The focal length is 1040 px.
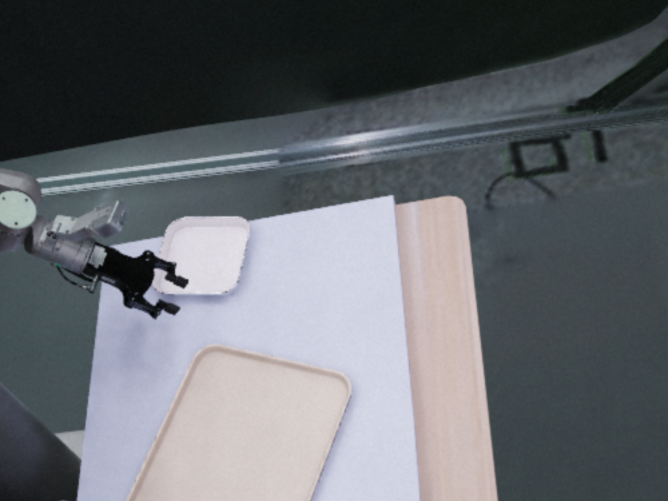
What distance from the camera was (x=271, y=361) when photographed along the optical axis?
61.16 inches

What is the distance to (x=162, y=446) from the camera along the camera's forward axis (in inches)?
59.74

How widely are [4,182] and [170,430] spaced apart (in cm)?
42.8

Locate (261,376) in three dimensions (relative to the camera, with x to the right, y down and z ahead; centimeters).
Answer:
(-10.9, 18.7, 155.0)

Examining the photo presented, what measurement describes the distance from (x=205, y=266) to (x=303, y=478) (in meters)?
0.421

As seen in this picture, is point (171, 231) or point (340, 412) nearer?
point (340, 412)

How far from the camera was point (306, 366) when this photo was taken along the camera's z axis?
1.529 metres

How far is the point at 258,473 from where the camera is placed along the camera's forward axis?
4.786 ft

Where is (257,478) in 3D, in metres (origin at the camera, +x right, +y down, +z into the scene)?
(-0.108, 0.321, 1.454)

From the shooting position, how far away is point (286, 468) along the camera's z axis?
145.4 centimetres

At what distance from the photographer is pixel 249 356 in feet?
5.143

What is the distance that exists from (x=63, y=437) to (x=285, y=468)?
70.8 cm

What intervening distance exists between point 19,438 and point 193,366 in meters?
0.272

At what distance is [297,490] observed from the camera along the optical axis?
143.0 centimetres

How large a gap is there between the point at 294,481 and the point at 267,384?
0.539 ft

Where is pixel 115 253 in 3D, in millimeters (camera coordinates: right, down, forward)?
(-320, 4, 1525)

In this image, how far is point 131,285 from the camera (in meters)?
1.515

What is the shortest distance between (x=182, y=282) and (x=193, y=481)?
0.971ft

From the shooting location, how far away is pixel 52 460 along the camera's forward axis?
5.073ft
